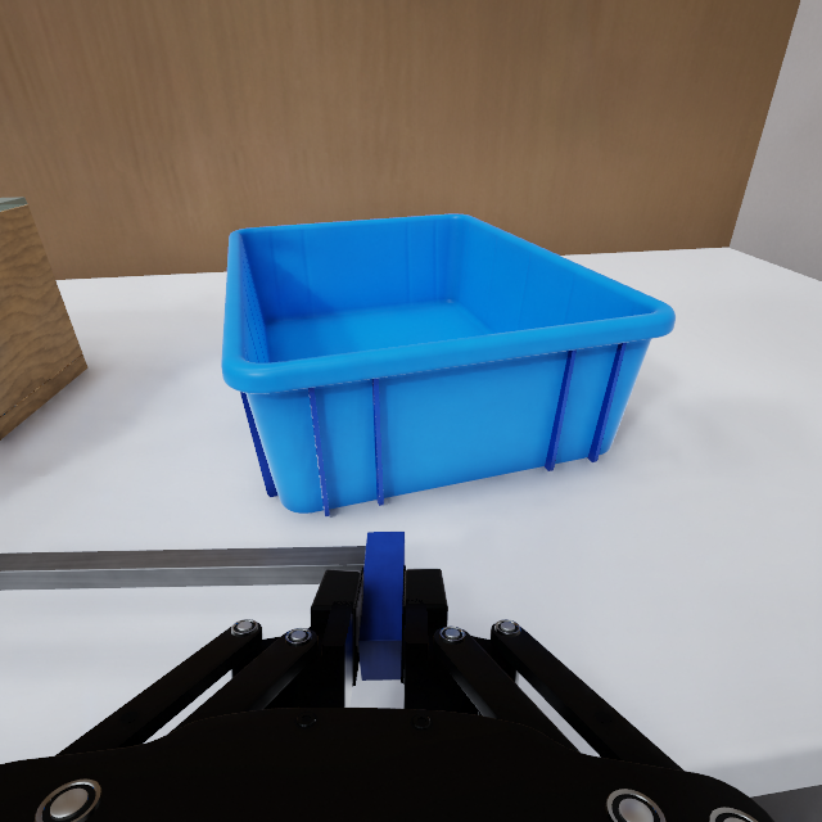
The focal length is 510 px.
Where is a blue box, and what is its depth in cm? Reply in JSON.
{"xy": [559, 358], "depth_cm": 19.8}
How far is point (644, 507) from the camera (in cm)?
20.7
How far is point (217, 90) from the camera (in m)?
0.449
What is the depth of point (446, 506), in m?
0.210
